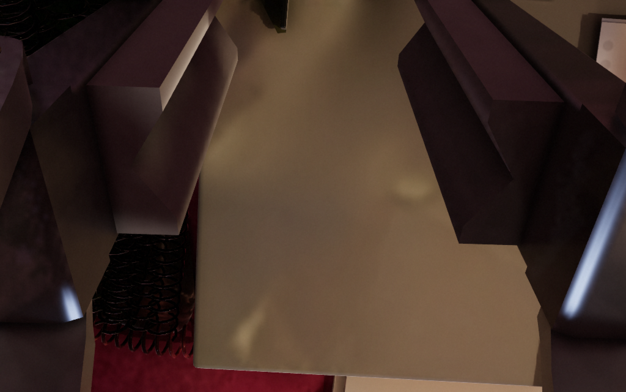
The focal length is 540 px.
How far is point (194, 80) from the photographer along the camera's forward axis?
8.7cm

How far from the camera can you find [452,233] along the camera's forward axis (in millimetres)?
190

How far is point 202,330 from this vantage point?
19.4 cm

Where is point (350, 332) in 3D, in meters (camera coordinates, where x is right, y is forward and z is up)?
(0.014, 0.195, -0.049)

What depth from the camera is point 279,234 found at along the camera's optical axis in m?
0.189

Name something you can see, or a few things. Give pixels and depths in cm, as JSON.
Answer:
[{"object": "loose spiral coil", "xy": [170, 263], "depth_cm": 22.5}]

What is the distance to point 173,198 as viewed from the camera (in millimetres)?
66

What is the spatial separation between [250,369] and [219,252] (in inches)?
1.77

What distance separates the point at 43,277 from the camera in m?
0.052

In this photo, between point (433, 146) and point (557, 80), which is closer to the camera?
point (557, 80)

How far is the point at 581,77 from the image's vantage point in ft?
0.198

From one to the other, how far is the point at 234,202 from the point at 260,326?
0.046 metres

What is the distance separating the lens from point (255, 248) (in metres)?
0.190

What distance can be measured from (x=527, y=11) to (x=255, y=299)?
0.440 ft

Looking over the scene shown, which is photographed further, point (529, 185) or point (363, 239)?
point (363, 239)

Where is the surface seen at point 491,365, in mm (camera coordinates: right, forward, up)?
(65, 198, -62)

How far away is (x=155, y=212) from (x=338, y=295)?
136 mm
